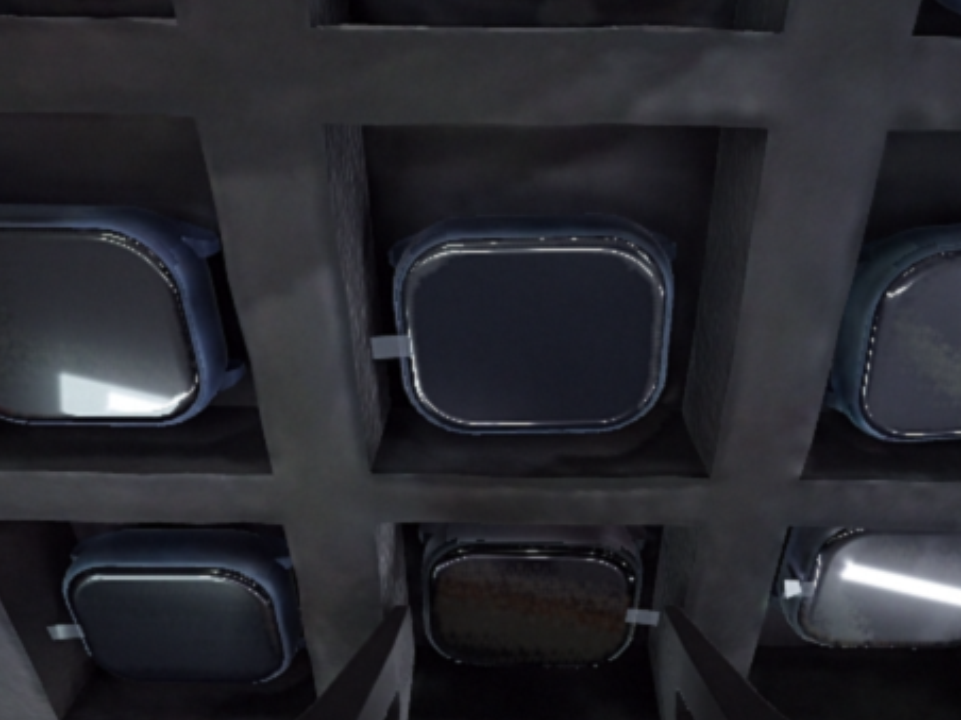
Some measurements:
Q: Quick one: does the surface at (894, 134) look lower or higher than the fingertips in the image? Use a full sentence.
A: In the image, the surface at (894, 134) appears higher than the fingertips.
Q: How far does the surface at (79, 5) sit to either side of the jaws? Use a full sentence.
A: The left/right gap between the gripper fingers and the surface at (79, 5) measures 6.8 centimetres left.
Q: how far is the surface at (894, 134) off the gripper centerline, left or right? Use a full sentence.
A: Measured sideways from the fingers, the position of the surface at (894, 134) is 5.7 centimetres right.
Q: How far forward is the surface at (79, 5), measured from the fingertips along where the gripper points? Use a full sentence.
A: The forward offset of the surface at (79, 5) from the gripper's fingertips along the gripper's axis is 1.1 centimetres.
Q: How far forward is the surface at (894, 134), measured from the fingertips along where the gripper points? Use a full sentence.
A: The remaining forward travel before the fingers are even with the surface at (894, 134) is 1.2 centimetres.
